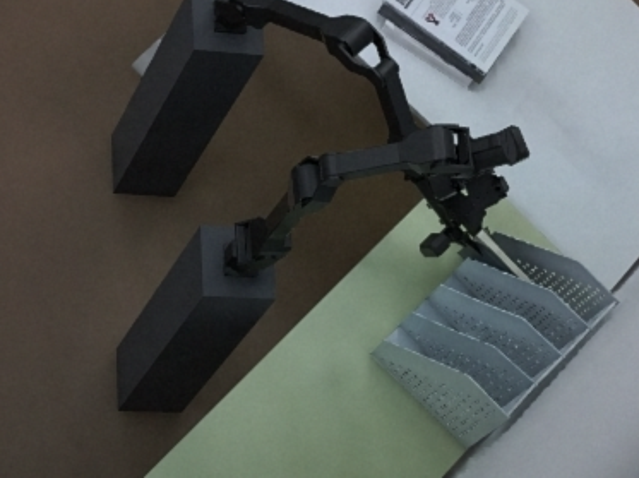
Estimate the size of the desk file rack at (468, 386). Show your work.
Actual size ≈ 39.2 cm
Edges: (420, 404), (567, 257)
Apparent size = √((567 - 420)² + (404 - 257)²) = 208 px
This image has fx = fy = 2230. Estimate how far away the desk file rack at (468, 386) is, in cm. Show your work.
Depth = focal length · actual size / apparent size = 2230 · 39.2 / 208 = 420.3 cm
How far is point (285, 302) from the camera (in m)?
4.99
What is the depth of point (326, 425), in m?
4.14
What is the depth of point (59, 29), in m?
5.04
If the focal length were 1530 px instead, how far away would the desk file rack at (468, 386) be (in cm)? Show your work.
Depth = focal length · actual size / apparent size = 1530 · 39.2 / 208 = 288.3 cm
